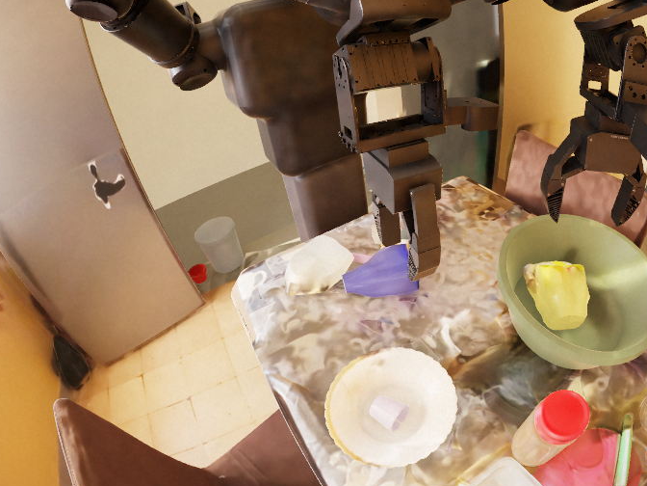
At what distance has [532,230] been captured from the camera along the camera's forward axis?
1.502 ft

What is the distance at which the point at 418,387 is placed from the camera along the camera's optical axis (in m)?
0.365

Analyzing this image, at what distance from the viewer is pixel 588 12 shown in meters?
0.188

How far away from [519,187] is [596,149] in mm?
477

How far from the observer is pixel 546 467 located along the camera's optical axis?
0.247 meters

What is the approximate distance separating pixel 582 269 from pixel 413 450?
0.363 meters

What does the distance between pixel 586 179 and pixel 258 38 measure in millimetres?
688

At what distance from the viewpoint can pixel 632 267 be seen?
351mm

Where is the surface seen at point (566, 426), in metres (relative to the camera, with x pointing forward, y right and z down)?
(0.203, 0.225, 0.176)

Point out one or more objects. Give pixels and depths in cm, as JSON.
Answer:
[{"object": "small tub", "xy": [388, 409], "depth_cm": 33.7}, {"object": "white bowl", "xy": [347, 430], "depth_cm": 32.7}, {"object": "yellow crumpled wrapper", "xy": [563, 293], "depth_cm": 35.7}]

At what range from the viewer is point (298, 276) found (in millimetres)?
539

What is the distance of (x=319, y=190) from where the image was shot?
2.366ft

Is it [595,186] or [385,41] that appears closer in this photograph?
[385,41]

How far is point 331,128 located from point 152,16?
0.424 m

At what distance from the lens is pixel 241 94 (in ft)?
1.684

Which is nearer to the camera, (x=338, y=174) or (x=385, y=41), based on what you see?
(x=385, y=41)

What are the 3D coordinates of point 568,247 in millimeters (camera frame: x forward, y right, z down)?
(456, 440, 13)

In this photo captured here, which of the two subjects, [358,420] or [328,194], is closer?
[358,420]
